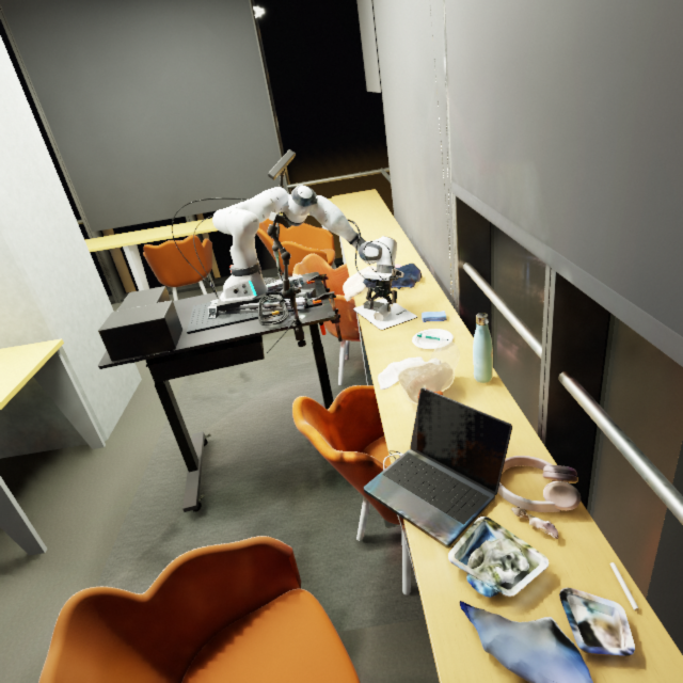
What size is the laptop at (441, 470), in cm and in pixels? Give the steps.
Actual size ≈ 35.0 cm
Endpoints: (411, 524), (477, 409)
Apparent size = √((477 - 411)² + (524 - 409)²) = 133 px
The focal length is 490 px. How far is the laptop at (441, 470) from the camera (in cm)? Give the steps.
Distance from the camera = focal length · actual size / apparent size = 490 · 35.0 / 133 = 128.9 cm
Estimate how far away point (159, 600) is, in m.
1.313
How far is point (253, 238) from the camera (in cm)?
211.9
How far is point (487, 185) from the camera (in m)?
1.718
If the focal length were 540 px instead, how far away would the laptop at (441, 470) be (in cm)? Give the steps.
Distance from the camera = focal length · actual size / apparent size = 540 · 35.0 / 133 = 142.1 cm
